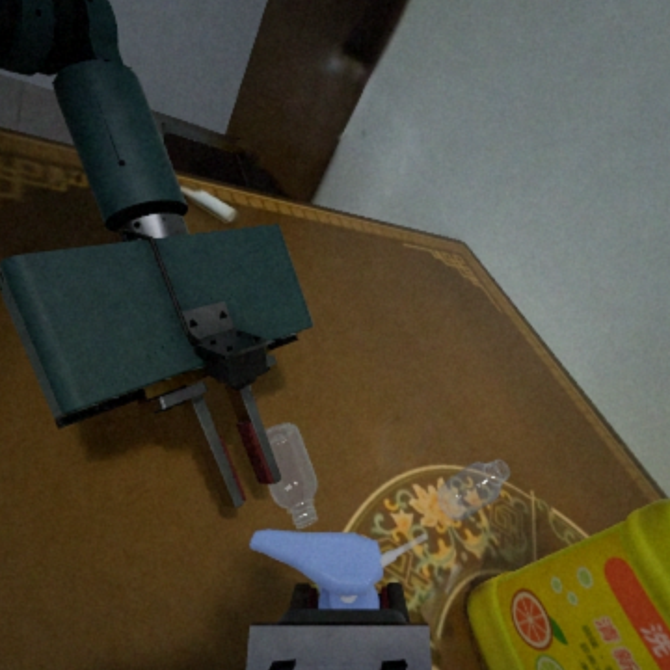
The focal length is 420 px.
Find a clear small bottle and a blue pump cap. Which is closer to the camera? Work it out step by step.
Clear small bottle: pixel (486, 482), depth: about 35.9 cm
Blue pump cap: pixel (354, 587), depth: about 11.5 cm
Compare the depths: 11.5 < 35.9
Closer to the camera: blue pump cap
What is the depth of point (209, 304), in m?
0.24
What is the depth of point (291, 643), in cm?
6.3
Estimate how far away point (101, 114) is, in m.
0.23
